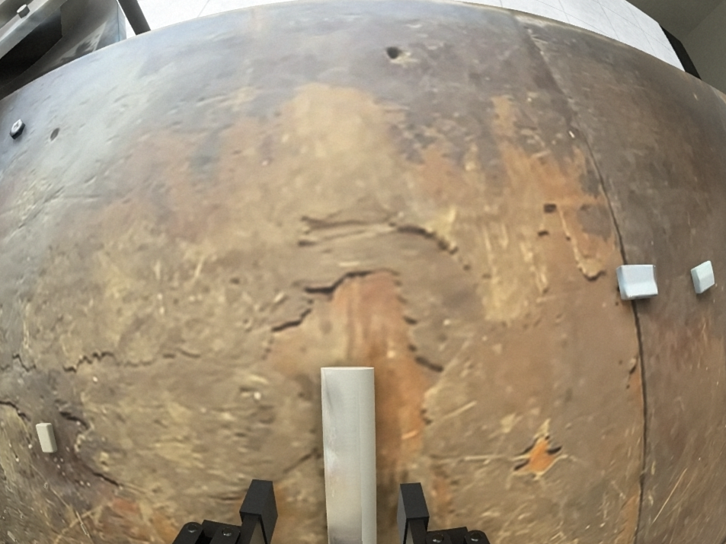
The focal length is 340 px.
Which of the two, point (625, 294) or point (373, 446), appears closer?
point (373, 446)

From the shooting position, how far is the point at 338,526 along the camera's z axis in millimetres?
97

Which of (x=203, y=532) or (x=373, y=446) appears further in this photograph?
(x=373, y=446)

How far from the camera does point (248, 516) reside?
0.258ft

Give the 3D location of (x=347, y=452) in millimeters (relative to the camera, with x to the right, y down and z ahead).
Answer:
(-5, 59, 101)

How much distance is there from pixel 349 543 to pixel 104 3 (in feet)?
1.446

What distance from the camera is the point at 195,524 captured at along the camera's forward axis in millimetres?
69

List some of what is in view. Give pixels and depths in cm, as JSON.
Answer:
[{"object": "small whitish block", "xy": [628, 277], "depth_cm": 13.8}, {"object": "light grey cylinder", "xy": [347, 489], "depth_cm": 9.8}]

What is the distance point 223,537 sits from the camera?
0.220ft

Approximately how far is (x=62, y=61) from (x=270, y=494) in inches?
13.74

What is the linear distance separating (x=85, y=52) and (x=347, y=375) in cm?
31.8

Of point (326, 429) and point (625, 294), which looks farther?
point (625, 294)

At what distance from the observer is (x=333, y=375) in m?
0.106

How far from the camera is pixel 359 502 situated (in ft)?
0.322

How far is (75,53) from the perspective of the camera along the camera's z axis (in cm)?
17.2

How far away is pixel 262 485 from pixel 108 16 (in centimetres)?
36.9

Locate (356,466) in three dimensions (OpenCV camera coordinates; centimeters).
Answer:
(-0.2, 6.5, 10.0)

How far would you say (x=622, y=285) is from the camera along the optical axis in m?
0.140
